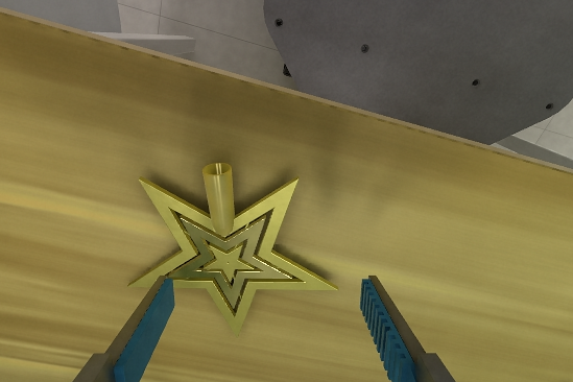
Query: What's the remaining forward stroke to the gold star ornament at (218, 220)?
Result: 3.3 cm
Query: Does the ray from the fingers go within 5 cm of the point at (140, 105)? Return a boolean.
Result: false
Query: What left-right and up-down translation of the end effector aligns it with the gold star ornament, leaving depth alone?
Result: 2.9 cm left / 2.3 cm up
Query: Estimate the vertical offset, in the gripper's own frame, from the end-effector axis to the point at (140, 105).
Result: 8.7 cm up
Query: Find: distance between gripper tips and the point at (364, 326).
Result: 12.6 cm
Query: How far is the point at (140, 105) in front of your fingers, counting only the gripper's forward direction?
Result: 3.8 cm
